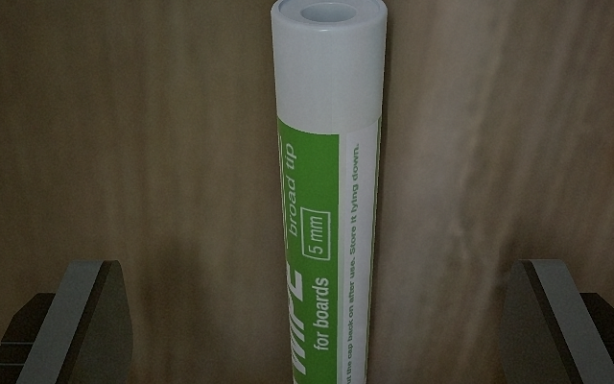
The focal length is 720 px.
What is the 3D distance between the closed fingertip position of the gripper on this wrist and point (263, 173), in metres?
0.032

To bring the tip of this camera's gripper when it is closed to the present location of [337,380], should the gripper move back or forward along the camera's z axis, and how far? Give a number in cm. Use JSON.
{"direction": "forward", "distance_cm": 2.8}

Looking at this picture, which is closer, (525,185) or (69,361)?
(69,361)

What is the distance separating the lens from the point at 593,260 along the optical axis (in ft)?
0.502

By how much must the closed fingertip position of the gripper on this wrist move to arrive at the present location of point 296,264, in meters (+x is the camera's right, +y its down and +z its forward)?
(-0.004, -0.005, 0.014)

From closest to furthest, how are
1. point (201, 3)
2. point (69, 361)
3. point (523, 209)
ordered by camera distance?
point (69, 361), point (201, 3), point (523, 209)

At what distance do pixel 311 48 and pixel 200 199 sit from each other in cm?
4.9

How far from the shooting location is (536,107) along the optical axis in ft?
0.437

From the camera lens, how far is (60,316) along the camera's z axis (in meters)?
0.102

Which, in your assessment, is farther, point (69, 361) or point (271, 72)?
point (271, 72)

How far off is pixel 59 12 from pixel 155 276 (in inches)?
2.34

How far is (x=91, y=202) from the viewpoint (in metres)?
0.145

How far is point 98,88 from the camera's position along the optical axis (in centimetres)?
13.2

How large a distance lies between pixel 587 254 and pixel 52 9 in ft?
0.379

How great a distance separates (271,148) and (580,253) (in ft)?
0.227

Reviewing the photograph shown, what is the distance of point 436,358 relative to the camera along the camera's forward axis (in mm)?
169

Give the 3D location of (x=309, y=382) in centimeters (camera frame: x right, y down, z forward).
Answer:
(0.1, 4.0, 15.1)

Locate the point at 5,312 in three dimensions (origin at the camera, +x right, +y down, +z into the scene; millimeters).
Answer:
(-68, 27, 162)

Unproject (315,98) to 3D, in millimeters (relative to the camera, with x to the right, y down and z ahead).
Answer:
(1, -15, 112)

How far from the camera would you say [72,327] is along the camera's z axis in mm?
100

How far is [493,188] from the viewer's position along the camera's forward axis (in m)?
0.143

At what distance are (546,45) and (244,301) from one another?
8.2cm

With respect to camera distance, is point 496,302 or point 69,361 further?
point 496,302

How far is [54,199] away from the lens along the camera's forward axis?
14.5 centimetres

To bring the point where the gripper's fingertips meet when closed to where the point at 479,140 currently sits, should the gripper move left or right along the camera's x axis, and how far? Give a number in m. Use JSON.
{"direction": "right", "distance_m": 0.031}

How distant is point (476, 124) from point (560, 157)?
1.9 cm

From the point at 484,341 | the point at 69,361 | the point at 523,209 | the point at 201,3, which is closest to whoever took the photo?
the point at 69,361
